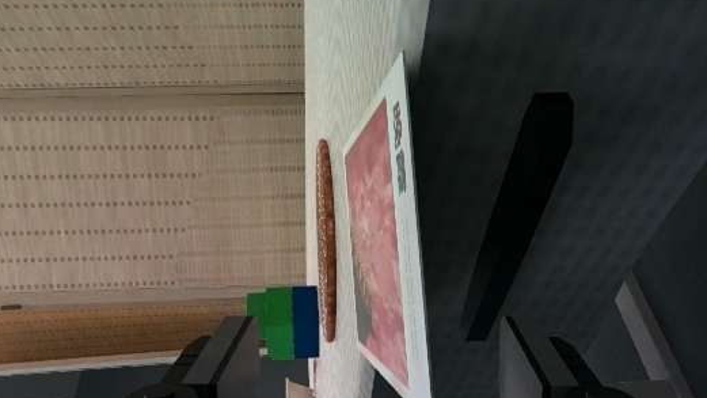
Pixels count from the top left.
nearer to lens (the brown round woven coaster near (x=326, y=177) / the green block near (x=278, y=323)) = the brown round woven coaster
nearer to lens (the spot at (x=167, y=3) / the spot at (x=485, y=273)) = the spot at (x=485, y=273)
nearer to lens (the spot at (x=236, y=306) / the spot at (x=631, y=114)) = the spot at (x=631, y=114)
the spot at (x=22, y=208) depth value = 1.527 m
